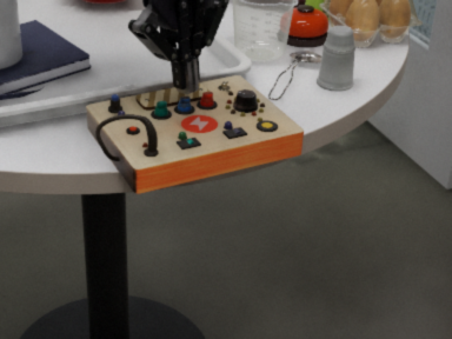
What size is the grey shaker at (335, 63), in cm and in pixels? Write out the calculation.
Real size ≈ 7.8 cm
Edges: (335, 90), (337, 25)
Apparent size = √((337 - 335)² + (90 - 25)²) = 65 px
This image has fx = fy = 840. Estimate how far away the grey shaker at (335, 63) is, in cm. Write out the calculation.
Depth = focal length · real size / apparent size = 840 · 7.8 / 65 = 100.8 cm
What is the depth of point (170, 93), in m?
0.952
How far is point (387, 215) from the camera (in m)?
2.070
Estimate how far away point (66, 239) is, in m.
1.997
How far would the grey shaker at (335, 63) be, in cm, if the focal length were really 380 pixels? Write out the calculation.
Depth = focal length · real size / apparent size = 380 · 7.8 / 65 = 45.6 cm
